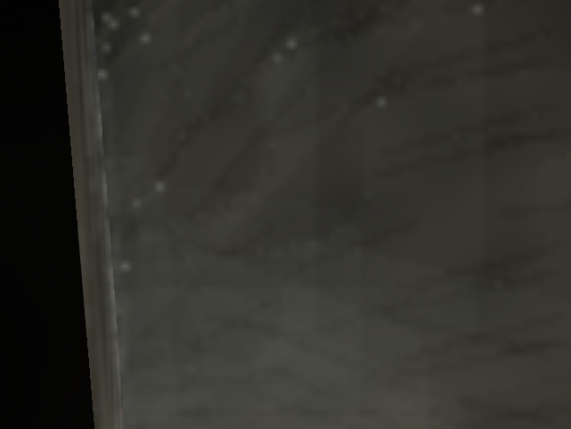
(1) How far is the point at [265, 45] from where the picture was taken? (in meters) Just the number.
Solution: 3.08
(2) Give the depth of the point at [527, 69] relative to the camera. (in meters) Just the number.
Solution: 3.12
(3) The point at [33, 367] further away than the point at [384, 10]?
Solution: no
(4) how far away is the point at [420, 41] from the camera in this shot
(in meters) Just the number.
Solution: 3.09
